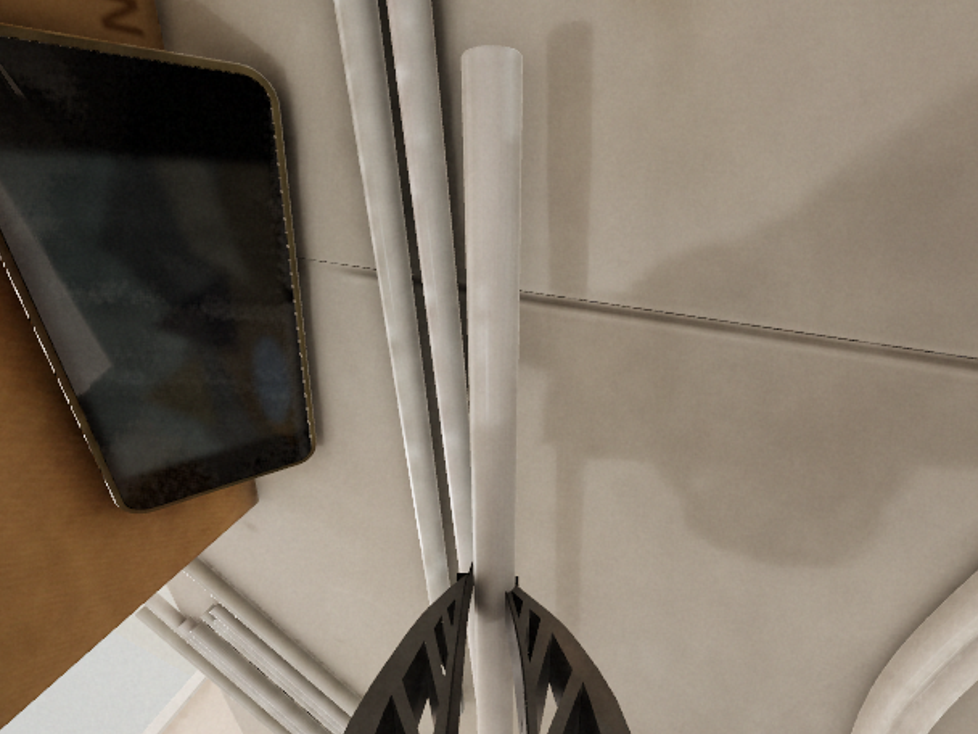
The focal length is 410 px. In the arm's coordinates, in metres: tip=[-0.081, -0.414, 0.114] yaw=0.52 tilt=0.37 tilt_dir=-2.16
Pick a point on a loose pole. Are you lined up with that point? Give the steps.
Loose pole: pixel (262, 681)
Spot straight below the gripper: (538, 448)
Gap right in the picture ≈ -0.250 m
Gap up in the picture ≈ -0.344 m
Picture right, in the arm's axes = (cos(yaw), sin(yaw)) = (cos(0.52), sin(0.52)) = (0.868, 0.497)
Picture up, in the arm's axes = (-sin(yaw), cos(yaw)) = (-0.497, 0.868)
Move = gap right * picture right + gap up * picture up = -0.250 * (0.868, 0.497) + (-0.344) * (-0.497, 0.868) = (-0.046, -0.423) m
New position = tip + move = (-0.081, -0.414) + (-0.046, -0.423) = (-0.127, -0.837) m
Length of the move = sqrt((-0.046)^2 + (-0.423)^2) = 0.425 m
Lined up (within 0.02 m)? 0.425 >= 0.02, so no
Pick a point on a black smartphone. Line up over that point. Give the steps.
Black smartphone: pixel (198, 322)
Spot straight below the gripper: (538, 448)
Gap right in the picture ≈ -0.124 m
Gap up in the picture ≈ 0.053 m
Picture right, in the arm's axes = (cos(yaw), sin(yaw)) = (cos(0.52), sin(0.52)) = (0.868, 0.497)
Picture up, in the arm's axes = (-sin(yaw), cos(yaw)) = (-0.497, 0.868)
Move = gap right * picture right + gap up * picture up = -0.124 * (0.868, 0.497) + 0.053 * (-0.497, 0.868) = (-0.134, -0.016) m
New position = tip + move = (-0.081, -0.414) + (-0.134, -0.016) = (-0.215, -0.430) m
Length of the move = sqrt((-0.134)^2 + (-0.016)^2) = 0.135 m
Lined up to begin with (within 0.02 m)? 0.135 >= 0.02, so no
